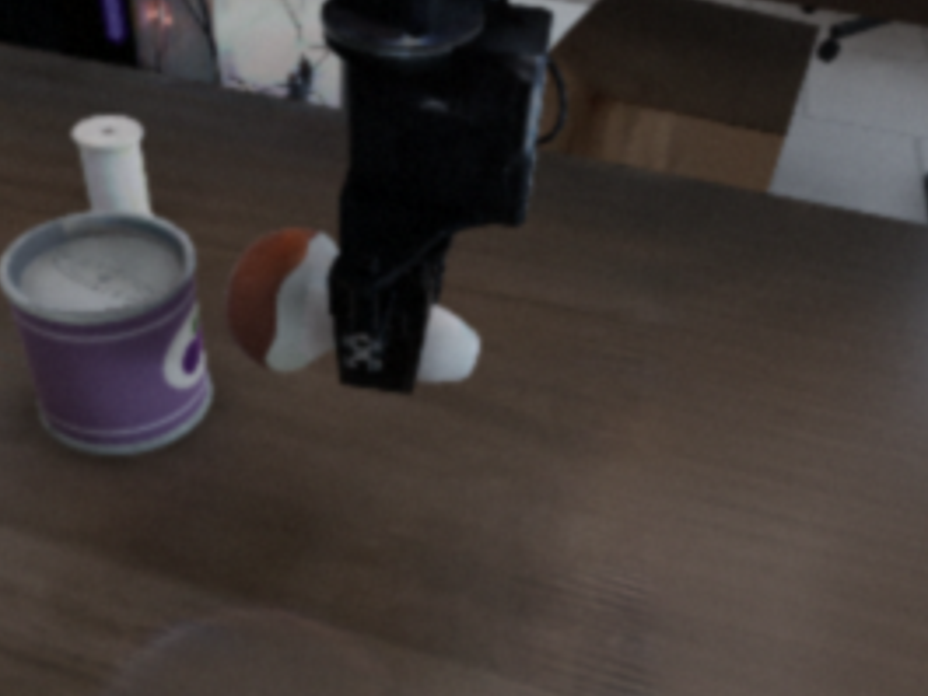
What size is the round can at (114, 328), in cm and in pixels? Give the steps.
Real size ≈ 8.7 cm
Edges: (80, 213), (150, 447)
Size in the image = √((150 − 80)² + (447 − 213)²) = 244 px
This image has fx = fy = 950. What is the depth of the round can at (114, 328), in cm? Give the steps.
Distance = focal length × real size ÷ size in the image = 950 × 8.7 ÷ 244 = 33.9 cm
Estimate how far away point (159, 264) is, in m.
0.334
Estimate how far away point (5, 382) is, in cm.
36.5
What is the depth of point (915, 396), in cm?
39.5
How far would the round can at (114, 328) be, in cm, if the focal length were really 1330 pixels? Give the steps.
Distance = focal length × real size ÷ size in the image = 1330 × 8.7 ÷ 244 = 47.4 cm
